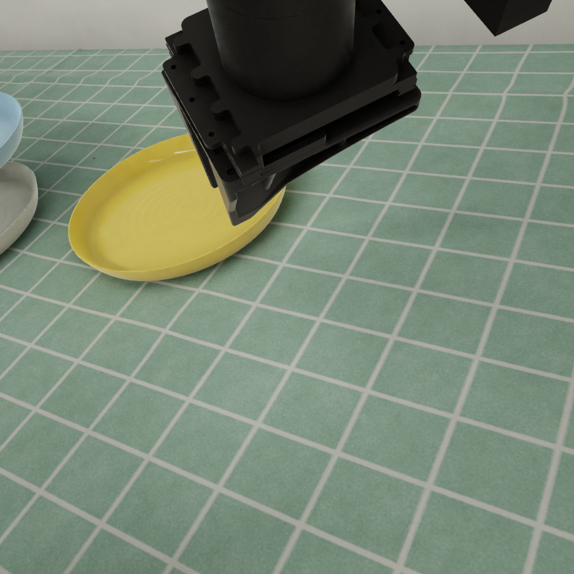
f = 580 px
[request] I want the one farther from the camera, the spot at x=110, y=91 or the spot at x=26, y=297. Reply in plain English.
[reply] The spot at x=110, y=91 is more distant.
[request] Is the spot at x=455, y=253 nearer the camera than the spot at x=122, y=169, or is it the reverse? Reply in plain English.
[reply] It's the spot at x=455, y=253.
[request] Need the closer of the spot at x=451, y=477 and the spot at x=447, y=339 to the camera. Reply in plain English.
[reply] Pretty sure it's the spot at x=451, y=477.
